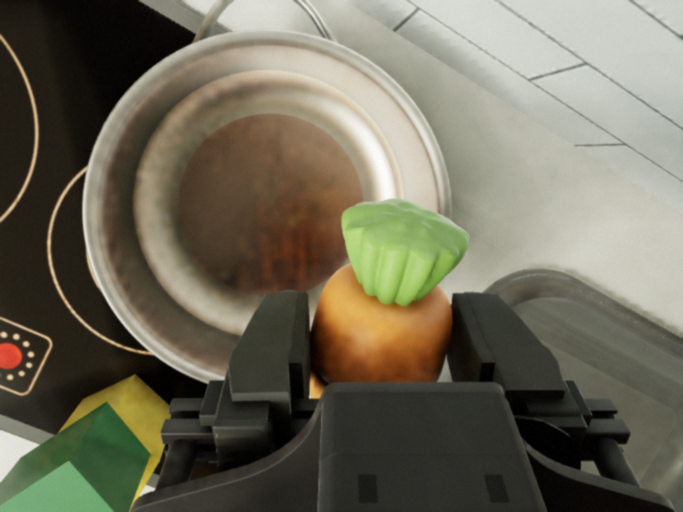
For the surface at (616,281) and the surface at (334,329), which is farther from the camera? the surface at (616,281)
How much extra distance from the camera does the surface at (600,149) have compared with the surface at (639,92)? approximately 2.7 in
Looking at this photo, is the surface at (598,330) or the surface at (94,259) farther from where the picture was taken? the surface at (598,330)
Would you say the surface at (46,364) sits under 5 in away from the camera? no
What is the true 3D distance from the surface at (616,281) to the surface at (600,149)? approximately 2.7 in
